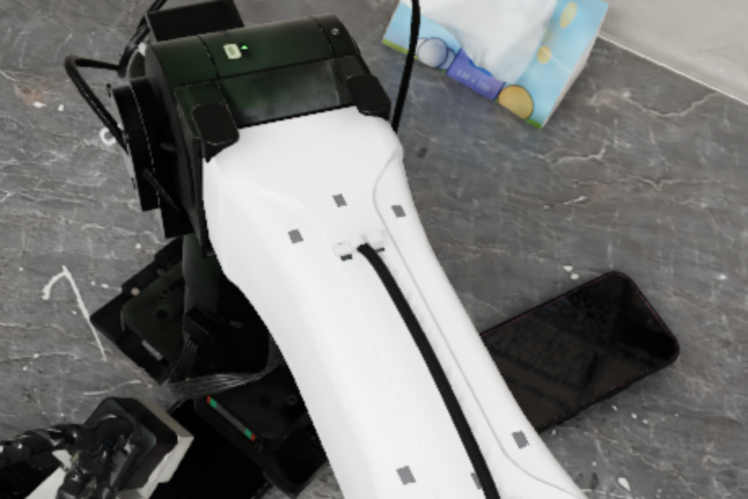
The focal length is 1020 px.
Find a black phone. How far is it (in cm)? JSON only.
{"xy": [559, 340], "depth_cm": 65.4}
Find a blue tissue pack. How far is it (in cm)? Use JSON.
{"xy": [540, 46], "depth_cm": 70.5}
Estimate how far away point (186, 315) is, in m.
0.447
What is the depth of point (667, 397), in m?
0.662
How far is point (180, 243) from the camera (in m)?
0.544
